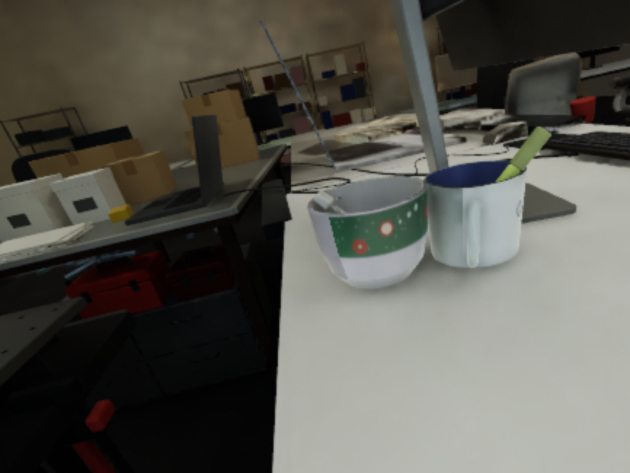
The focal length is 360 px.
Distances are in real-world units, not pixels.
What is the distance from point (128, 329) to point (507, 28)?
72.3 cm

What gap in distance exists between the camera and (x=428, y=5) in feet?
1.515

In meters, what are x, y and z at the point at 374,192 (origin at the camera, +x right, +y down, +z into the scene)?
(0.082, -0.052, 0.457)

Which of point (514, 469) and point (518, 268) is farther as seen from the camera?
point (518, 268)

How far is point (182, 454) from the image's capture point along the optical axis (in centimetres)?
130.0

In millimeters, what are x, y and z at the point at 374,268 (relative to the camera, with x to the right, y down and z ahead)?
(66, 35, 362)

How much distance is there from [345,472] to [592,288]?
10.46 inches

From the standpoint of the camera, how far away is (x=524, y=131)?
931mm

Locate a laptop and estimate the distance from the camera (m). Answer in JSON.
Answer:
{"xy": [377, 150], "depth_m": 1.171}

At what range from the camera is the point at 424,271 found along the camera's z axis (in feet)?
1.314

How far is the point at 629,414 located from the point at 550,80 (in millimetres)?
1554

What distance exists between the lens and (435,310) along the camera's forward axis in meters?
0.325

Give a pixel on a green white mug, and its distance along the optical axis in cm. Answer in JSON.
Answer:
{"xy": [360, 246], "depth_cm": 35.2}

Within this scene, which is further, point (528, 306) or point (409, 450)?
point (528, 306)

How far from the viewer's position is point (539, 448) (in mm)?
181

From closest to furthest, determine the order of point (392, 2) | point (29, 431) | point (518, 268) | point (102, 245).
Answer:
point (518, 268) → point (29, 431) → point (392, 2) → point (102, 245)

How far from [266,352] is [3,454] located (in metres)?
1.079

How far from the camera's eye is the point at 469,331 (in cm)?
28.6

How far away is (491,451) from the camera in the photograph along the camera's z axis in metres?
0.187
